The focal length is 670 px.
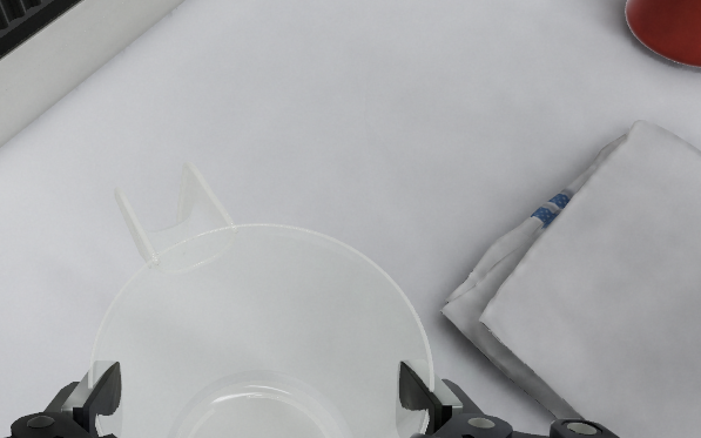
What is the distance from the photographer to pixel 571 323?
11.61 inches

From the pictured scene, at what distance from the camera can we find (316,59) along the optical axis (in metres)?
0.42

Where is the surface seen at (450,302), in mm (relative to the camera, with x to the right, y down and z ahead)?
(44, 38, 304)

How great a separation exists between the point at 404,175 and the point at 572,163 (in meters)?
0.09

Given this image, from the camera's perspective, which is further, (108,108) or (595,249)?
(108,108)

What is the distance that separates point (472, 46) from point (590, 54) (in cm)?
7.0

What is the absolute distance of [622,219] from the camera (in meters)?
0.33

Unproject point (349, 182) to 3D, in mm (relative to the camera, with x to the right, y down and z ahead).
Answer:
(-2, -19, 361)

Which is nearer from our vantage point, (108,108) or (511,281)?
(511,281)

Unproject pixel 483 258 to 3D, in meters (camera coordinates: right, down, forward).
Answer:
(0.061, 0.019, 0.324)

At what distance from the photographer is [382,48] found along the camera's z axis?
1.400ft

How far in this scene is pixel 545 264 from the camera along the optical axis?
0.31 meters

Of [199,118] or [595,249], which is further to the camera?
[199,118]

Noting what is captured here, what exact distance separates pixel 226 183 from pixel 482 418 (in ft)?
0.79

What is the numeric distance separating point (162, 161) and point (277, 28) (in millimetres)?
127

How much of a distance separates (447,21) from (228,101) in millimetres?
154

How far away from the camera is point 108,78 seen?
392 millimetres

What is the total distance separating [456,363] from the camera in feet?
1.00

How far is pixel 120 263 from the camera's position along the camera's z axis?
317mm

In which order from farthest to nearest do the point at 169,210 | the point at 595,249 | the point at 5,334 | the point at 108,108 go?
1. the point at 108,108
2. the point at 169,210
3. the point at 595,249
4. the point at 5,334

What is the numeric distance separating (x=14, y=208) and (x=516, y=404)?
26.4cm

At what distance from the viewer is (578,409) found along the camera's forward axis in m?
0.27

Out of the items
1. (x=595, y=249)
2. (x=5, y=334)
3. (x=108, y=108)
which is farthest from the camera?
(x=108, y=108)
